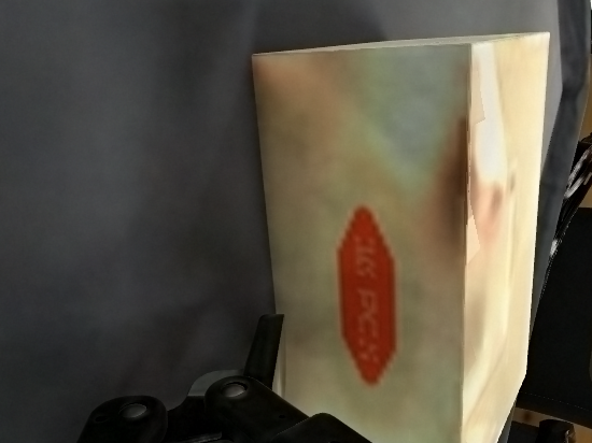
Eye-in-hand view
**Say the depth of point 304,215. Answer in centimeters. No need to be exact.**
approx. 15 centimetres

**Give me the depth of point 100,197. Answer in centimeters. No need to be exact.**
approx. 11 centimetres

**How far do you reckon point 476,85 is from point 304,215? Answer in centimeters. No need to be exact.**
approx. 6 centimetres

**So how far is point 404,74 from point 259,233? Answer in centimeters. No need to be exact.**
approx. 6 centimetres

